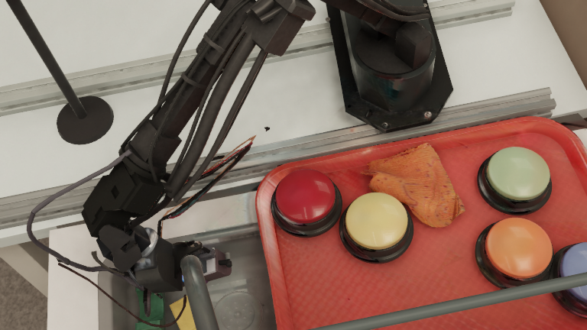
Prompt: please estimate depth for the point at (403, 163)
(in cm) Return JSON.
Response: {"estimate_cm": 81.0}

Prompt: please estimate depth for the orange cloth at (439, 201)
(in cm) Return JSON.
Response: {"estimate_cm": 78.7}

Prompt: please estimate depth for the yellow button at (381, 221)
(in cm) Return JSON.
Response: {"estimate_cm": 74.0}

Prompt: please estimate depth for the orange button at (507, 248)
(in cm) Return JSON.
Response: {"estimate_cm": 71.5}

